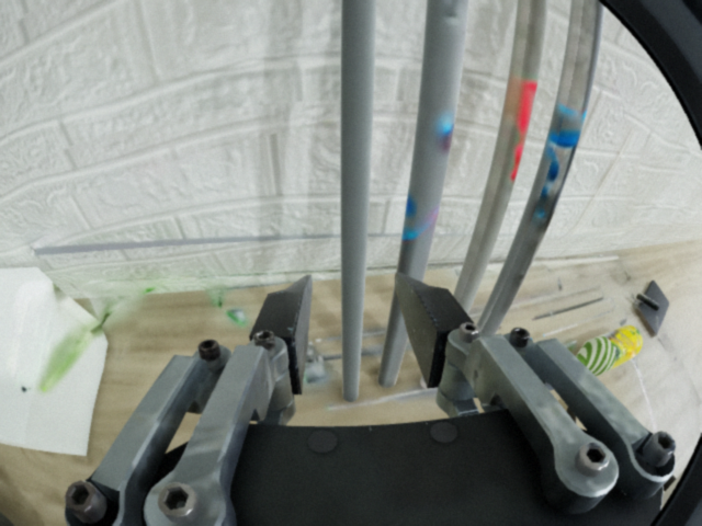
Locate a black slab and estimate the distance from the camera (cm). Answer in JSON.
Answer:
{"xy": [652, 307], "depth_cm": 39.1}

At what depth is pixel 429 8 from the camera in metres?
0.112

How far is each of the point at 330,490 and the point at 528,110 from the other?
195 millimetres

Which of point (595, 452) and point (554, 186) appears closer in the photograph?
point (595, 452)

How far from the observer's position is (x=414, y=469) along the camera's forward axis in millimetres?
37

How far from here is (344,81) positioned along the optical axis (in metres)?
0.133

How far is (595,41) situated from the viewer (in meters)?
0.110

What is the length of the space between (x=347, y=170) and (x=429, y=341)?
0.109m

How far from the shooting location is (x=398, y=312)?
9.58 inches

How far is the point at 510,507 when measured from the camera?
0.094 ft

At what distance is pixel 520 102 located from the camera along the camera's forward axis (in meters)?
0.142

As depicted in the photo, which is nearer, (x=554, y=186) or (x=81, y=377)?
(x=554, y=186)

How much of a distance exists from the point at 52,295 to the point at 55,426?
15.2 cm

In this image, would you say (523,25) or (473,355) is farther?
(523,25)

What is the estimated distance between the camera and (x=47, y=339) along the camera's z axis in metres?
0.210

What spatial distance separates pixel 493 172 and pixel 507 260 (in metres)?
0.093

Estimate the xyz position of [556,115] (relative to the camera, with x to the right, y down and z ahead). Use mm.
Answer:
(135, -97, 155)

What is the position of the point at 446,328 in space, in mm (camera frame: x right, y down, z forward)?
(26, 17, 78)
